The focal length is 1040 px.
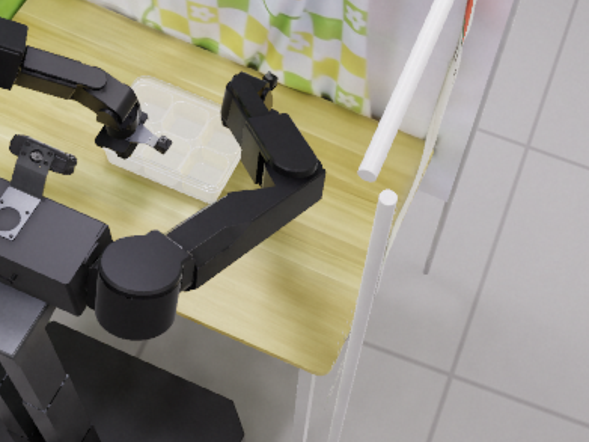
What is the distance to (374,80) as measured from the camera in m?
2.194

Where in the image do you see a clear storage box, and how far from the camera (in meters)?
[173,183], 2.179 meters

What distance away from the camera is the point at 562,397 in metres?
2.786

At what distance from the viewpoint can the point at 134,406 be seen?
2.490 meters

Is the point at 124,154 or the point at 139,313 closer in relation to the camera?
the point at 139,313

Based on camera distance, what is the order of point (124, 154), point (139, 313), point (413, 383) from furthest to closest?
1. point (413, 383)
2. point (124, 154)
3. point (139, 313)

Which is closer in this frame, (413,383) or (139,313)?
(139,313)

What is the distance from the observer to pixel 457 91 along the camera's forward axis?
212.6cm

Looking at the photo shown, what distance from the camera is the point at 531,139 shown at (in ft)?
10.456

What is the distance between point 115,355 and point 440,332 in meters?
0.896

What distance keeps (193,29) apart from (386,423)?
1.144 m

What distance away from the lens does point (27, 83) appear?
1.943 meters

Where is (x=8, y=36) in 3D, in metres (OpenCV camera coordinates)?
(-0.500, -0.323, 1.878)

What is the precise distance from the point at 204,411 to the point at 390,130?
1.497 m

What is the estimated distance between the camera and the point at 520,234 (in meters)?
3.024

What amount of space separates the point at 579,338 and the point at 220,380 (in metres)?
1.007

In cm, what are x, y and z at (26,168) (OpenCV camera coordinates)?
(-38.8, -7.7, 155.3)

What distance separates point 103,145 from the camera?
80.69 inches
